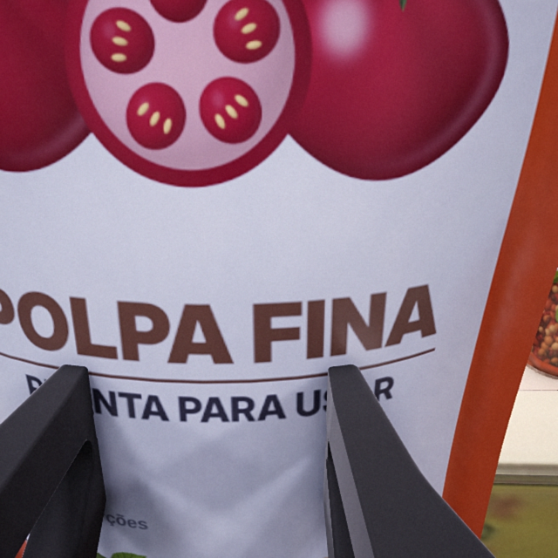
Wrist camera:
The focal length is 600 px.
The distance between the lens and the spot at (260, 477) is 3.6 inches.
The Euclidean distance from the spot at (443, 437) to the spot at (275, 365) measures 1.5 inches.
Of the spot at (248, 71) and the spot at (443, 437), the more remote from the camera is the spot at (443, 437).
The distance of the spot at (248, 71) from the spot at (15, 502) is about 2.2 inches.
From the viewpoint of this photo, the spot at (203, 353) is 3.3 inches away.
